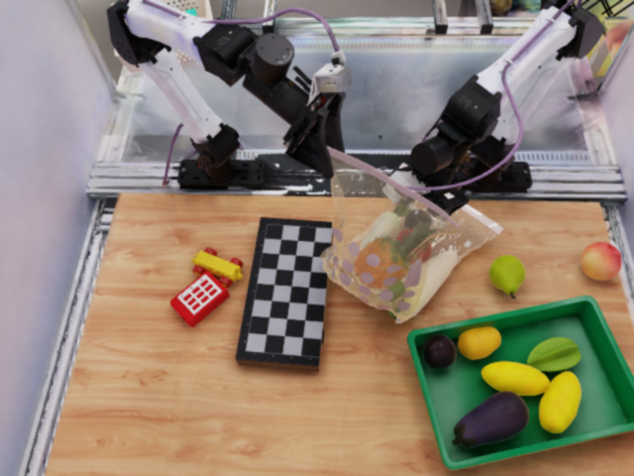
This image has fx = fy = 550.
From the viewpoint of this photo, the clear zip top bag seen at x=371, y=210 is 0.902 m away.
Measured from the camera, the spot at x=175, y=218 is 1.242 m away.
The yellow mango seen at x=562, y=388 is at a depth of 0.968 m.
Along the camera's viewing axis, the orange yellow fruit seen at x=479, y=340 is 1.013 m out.
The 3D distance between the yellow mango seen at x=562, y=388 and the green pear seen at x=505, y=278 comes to 0.224 m.
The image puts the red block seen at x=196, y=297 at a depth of 1.104 m.
